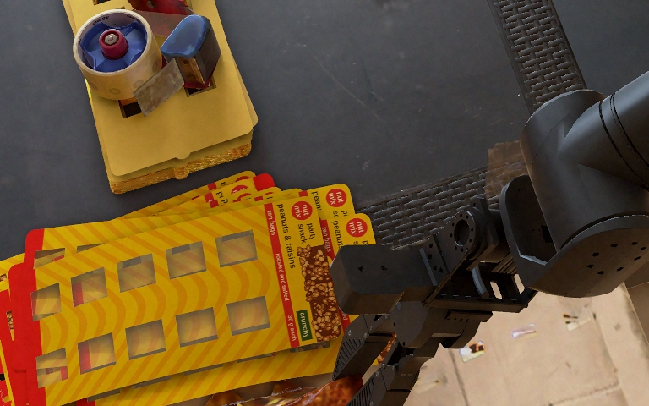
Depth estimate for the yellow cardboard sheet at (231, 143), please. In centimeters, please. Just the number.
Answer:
145
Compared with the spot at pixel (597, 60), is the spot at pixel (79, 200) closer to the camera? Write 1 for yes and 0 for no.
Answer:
1
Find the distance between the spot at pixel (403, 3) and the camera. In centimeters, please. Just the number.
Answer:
152
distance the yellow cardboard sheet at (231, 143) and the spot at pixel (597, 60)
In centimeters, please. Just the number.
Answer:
72
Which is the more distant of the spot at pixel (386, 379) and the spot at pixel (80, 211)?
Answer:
spot at pixel (80, 211)
